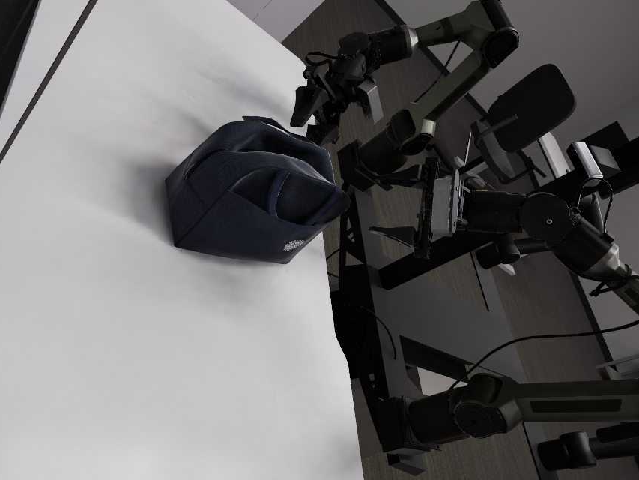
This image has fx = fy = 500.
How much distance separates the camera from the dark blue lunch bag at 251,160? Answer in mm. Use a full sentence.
The distance between the camera and the dark blue lunch bag at 251,160 comes out to 624 mm.
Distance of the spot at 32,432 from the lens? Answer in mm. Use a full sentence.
The distance between the camera and the spot at 32,432 comes out to 462 mm.
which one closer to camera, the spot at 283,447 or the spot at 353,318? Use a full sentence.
Out of the spot at 283,447 and the spot at 353,318, closest to the camera is the spot at 283,447.
